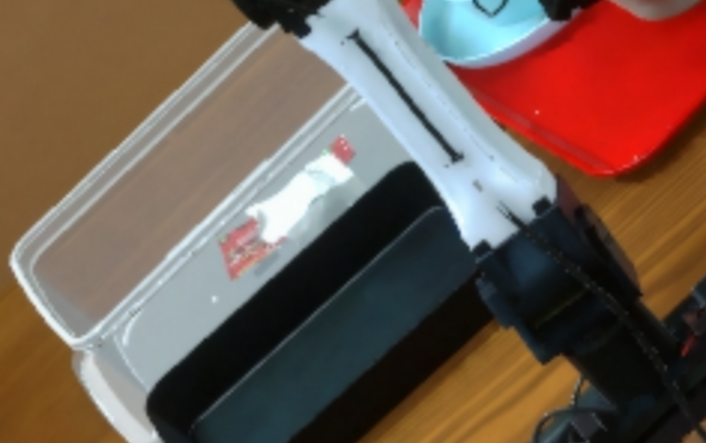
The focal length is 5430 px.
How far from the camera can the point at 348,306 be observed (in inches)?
154.21

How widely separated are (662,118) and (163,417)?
43.0 centimetres

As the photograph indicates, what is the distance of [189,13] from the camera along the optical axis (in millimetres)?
4228

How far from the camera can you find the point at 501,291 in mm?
3501

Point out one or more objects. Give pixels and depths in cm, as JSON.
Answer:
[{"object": "black rectangular container", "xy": [405, 249], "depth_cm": 391.8}]

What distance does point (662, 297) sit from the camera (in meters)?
3.676

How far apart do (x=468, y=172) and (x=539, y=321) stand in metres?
0.116

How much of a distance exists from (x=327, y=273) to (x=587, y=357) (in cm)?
45.5

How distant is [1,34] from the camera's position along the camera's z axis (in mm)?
4186

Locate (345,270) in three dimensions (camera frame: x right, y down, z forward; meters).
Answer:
(-0.005, 0.036, 3.933)

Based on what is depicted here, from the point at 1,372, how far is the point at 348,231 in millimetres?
387

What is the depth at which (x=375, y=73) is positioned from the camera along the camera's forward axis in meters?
3.462

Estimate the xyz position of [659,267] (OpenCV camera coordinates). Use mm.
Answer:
(209, 32, 3701)

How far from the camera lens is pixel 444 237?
12.779 ft

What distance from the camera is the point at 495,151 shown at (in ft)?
11.412
